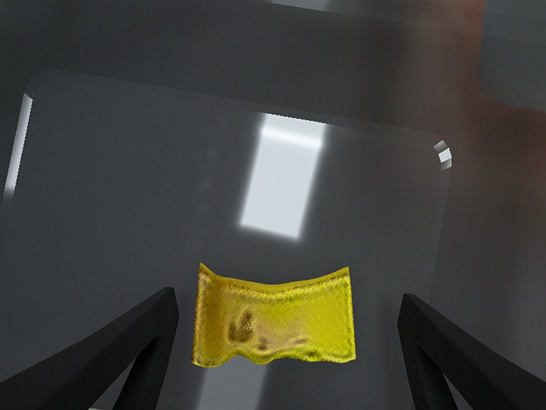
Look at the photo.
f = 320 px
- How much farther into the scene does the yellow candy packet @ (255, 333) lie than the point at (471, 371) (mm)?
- about 45 mm
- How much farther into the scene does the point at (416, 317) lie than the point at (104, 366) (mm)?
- about 22 mm
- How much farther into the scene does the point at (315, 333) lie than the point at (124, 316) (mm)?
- about 29 mm
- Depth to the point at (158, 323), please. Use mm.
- about 94 mm
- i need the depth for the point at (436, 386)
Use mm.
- about 87 mm
